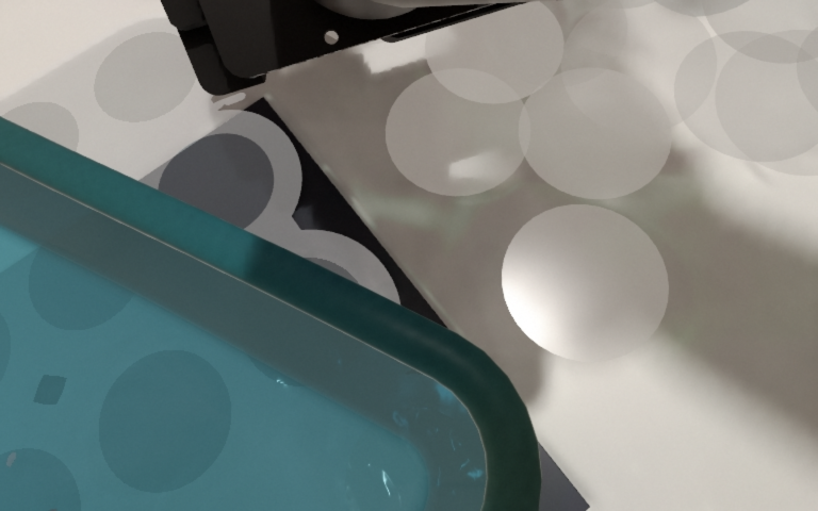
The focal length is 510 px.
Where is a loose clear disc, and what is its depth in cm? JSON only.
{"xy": [455, 138], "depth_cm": 21.8}
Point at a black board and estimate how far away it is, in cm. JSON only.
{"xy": [322, 205], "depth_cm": 21.3}
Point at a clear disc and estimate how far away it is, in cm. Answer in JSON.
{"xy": [667, 79], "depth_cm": 21.2}
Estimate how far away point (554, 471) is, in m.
0.18
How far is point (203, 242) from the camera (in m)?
0.12
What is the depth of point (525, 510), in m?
0.10
